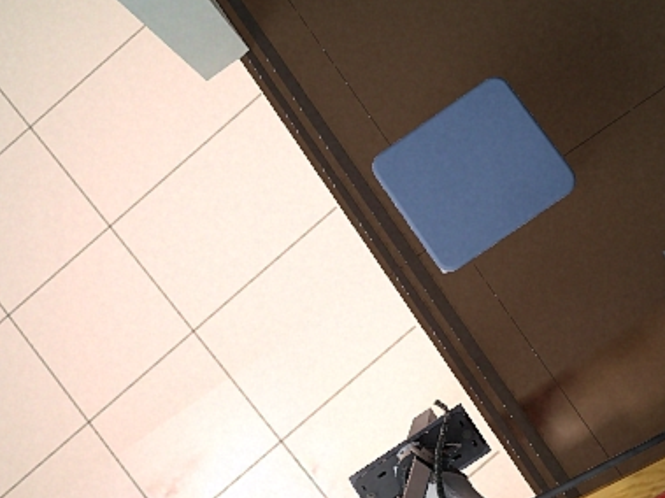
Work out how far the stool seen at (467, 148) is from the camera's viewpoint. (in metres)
Depth: 1.37m.
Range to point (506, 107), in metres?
1.37m from the camera.
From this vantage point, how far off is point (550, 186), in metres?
1.34m or so.
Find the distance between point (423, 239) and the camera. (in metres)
About 1.37m from the camera.
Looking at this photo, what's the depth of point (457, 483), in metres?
It's about 0.98m away.
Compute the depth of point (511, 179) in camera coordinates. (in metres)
Estimated at 1.35m.
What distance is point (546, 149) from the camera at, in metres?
1.35m from the camera.
